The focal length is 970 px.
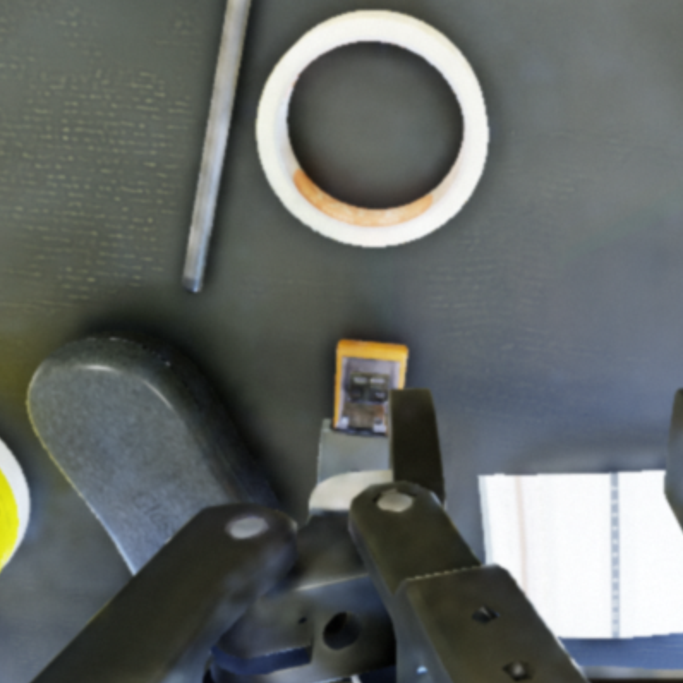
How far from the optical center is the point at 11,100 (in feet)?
1.397

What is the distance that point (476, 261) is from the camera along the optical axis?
0.435m

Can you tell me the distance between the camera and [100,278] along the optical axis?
45.7 cm

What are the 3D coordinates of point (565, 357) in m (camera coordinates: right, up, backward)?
(0.105, -0.008, -0.450)

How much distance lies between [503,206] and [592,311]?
2.58 inches

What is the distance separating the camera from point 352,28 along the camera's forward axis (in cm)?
37.4

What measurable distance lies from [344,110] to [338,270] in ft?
0.239

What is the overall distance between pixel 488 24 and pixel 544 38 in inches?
0.95

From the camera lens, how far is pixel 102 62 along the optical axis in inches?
16.33

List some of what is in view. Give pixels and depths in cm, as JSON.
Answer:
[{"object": "pale tape roll", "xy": [335, 215], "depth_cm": 41.1}]

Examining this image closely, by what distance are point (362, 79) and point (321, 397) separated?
15.3 centimetres

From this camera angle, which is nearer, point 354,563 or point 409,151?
point 354,563

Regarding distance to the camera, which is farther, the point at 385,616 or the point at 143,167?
the point at 143,167

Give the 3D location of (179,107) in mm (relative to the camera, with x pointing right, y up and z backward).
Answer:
(-69, 101, -419)

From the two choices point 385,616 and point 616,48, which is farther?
point 616,48

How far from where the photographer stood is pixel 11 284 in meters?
0.463

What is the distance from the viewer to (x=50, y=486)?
509 mm

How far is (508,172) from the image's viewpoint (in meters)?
0.416
